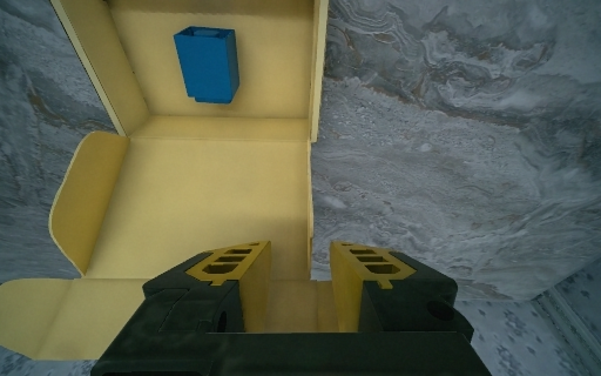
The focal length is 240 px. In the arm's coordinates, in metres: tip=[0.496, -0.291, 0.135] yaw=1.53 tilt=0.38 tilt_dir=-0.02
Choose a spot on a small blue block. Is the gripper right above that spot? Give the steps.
Small blue block: at (203, 74)
Going straight down, the gripper lands at: (300, 173)
Offset right in the image ≈ -0.064 m
Offset up in the image ≈ 0.059 m
Image right, in the arm's axes = (cos(yaw), sin(yaw)) = (cos(1.53), sin(1.53)) = (0.041, 0.999)
Image up, in the arm's axes = (-sin(yaw), cos(yaw)) = (-0.999, 0.041)
Move = offset right * image right + offset up * image up = -0.064 * (0.041, 0.999) + 0.059 * (-0.999, 0.041) = (-0.062, -0.062) m
Target = tip + move = (0.496, -0.291) + (-0.062, -0.062) = (0.434, -0.353) m
Distance to move = sqrt((-0.062)^2 + (-0.062)^2) = 0.088 m
Lined up (within 0.02 m)? 0.088 >= 0.02, so no
